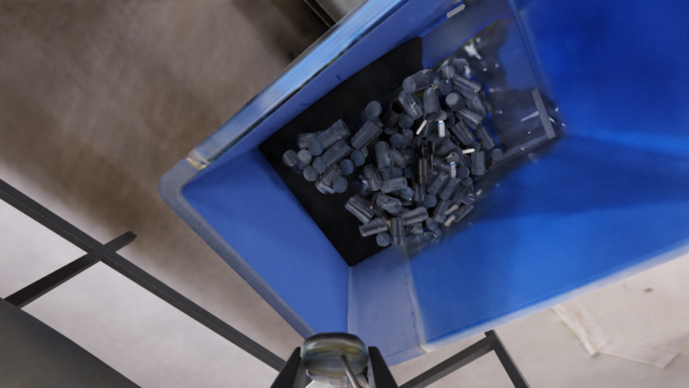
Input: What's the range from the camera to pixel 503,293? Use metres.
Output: approximately 0.301 m
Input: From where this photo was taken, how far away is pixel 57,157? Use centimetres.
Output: approximately 84.9 cm
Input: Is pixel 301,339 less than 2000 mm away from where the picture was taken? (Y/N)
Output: Y
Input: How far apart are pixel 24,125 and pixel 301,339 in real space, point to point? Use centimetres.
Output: approximately 137.3 cm
